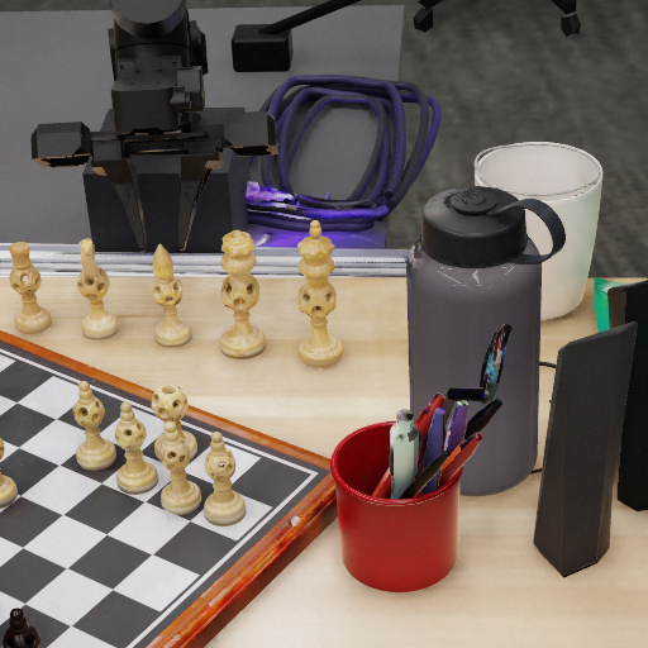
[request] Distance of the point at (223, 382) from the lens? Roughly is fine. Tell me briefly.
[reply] Maybe 52in.
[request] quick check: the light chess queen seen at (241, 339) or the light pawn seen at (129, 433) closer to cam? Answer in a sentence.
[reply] It's the light pawn.
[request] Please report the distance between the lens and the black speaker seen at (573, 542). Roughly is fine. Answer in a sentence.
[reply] The black speaker seen at (573, 542) sits about 43in away.
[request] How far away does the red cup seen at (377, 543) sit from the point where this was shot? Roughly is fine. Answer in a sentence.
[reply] The camera is 42in from the red cup seen at (377, 543).
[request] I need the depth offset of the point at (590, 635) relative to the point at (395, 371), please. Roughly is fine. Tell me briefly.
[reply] About -10in.
